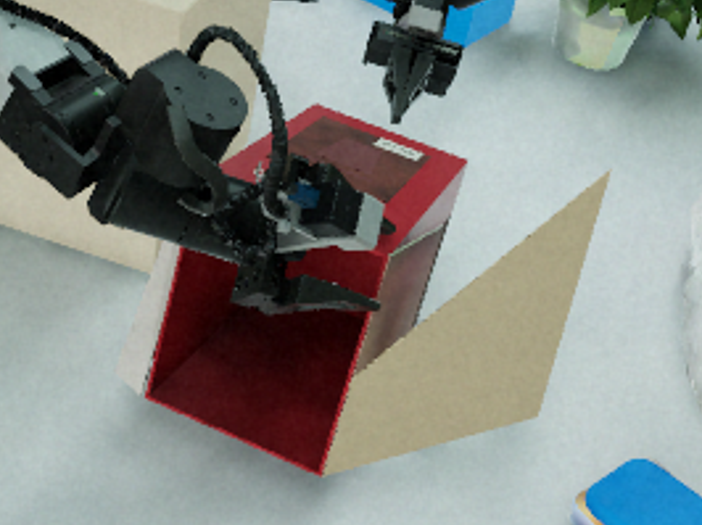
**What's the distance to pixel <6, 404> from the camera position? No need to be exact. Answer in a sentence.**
The estimated depth of pixel <6, 404> from the camera is 98 centimeters.

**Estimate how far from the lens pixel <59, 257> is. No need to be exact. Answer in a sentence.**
The distance from the camera to pixel <59, 257> is 114 centimeters.

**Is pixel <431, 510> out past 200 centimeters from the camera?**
No.

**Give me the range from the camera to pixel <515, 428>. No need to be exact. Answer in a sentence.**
Along the camera's viewing axis, pixel <515, 428> is 107 centimeters out.

